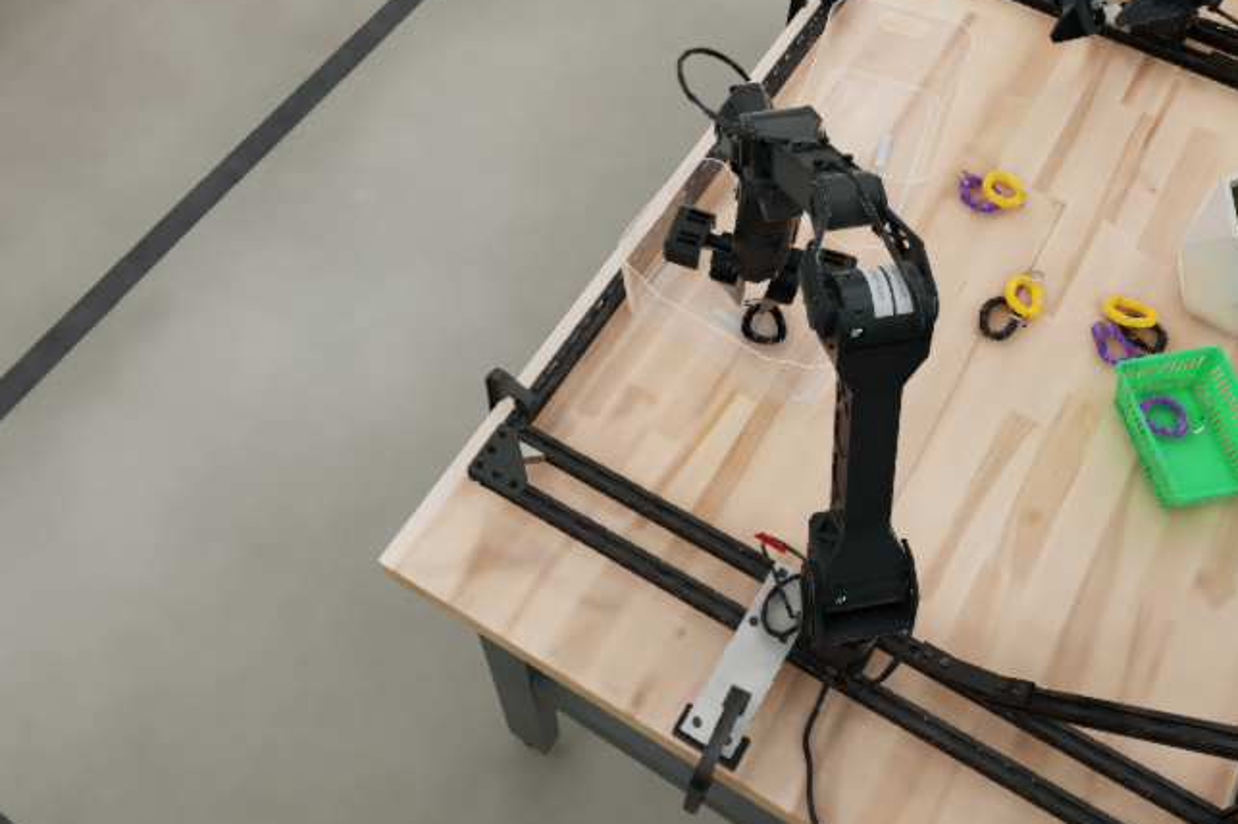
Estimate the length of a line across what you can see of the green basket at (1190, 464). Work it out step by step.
Physical size ≈ 15.8 cm
Edge pixels: (1162, 354), (1227, 496)
Size in the image = √((1227 − 1162)² + (496 − 354)²) = 156 px
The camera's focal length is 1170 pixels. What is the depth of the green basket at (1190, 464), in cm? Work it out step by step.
Depth = focal length × physical size / size in the image = 1170 × 15.8 / 156 = 118.5 cm
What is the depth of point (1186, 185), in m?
1.371
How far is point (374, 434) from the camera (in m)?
2.151
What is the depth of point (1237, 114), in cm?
142.9
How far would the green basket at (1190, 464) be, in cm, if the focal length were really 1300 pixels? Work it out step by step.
Depth = focal length × physical size / size in the image = 1300 × 15.8 / 156 = 131.7 cm
